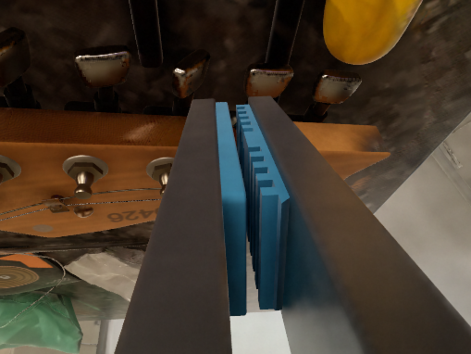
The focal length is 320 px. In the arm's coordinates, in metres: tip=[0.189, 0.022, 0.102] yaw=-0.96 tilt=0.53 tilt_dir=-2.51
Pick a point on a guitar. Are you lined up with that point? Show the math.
Guitar: at (14, 173)
Where the gripper would land: (221, 30)
Gap right in the image ≈ -0.068 m
Gap up in the image ≈ -0.015 m
Image right, in the arm's axes = (cos(yaw), sin(yaw)) = (cos(-0.96), sin(-0.96)) = (0.574, -0.819)
Image up, in the arm's axes = (-sin(yaw), cos(yaw)) = (0.819, 0.574)
Move = gap right * image right + gap up * image up = -0.068 * (0.574, -0.819) + (-0.015) * (0.819, 0.574) = (-0.051, 0.047) m
Target = tip + move = (0.189, 0.022) + (-0.051, 0.047) = (0.138, 0.069) m
Length of the move = sqrt((-0.051)^2 + 0.047^2) = 0.069 m
Lined up (within 0.02 m)? 0.069 >= 0.02, so no
